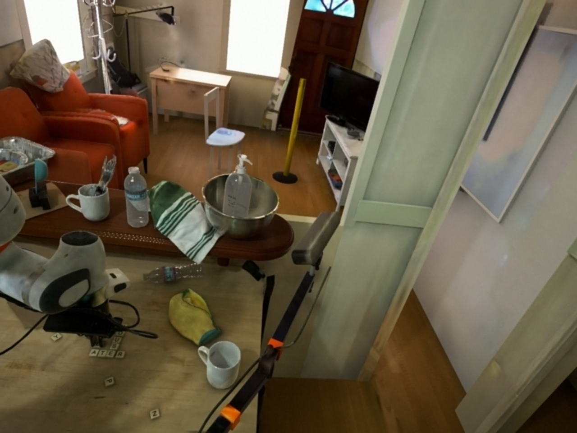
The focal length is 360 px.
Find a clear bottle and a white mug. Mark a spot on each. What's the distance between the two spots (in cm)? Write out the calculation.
Clear bottle: at (154, 277), depth ≈ 116.2 cm
White mug: at (224, 358), depth ≈ 95.4 cm
Difference in the image plane ≈ 32.0 cm
Depth difference = 116.2 - 95.4 = 20.8 cm
Distance = √(difference in the image plane² + depth difference²) = √(32.0² + 20.8²) = 38.2 cm
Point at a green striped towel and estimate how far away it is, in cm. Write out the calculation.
Pixel: (196, 231)
Edges: (165, 236), (197, 199)
Apparent size = √((197 - 165)² + (236 - 199)²) = 49 px
Real size ≈ 16.8 cm
Depth = focal length × real size / apparent size = 360 × 16.8 / 49 = 123.4 cm
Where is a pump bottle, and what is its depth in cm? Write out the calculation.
Pixel: (235, 190)
Edges: (224, 192), (250, 196)
Apparent size = √((250 - 224)² + (196 - 192)²) = 26 px
Real size ≈ 8.5 cm
Depth = focal length × real size / apparent size = 360 × 8.5 / 26 = 117.7 cm
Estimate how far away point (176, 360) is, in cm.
96.5
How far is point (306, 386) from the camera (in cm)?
198.1
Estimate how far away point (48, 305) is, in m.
0.70
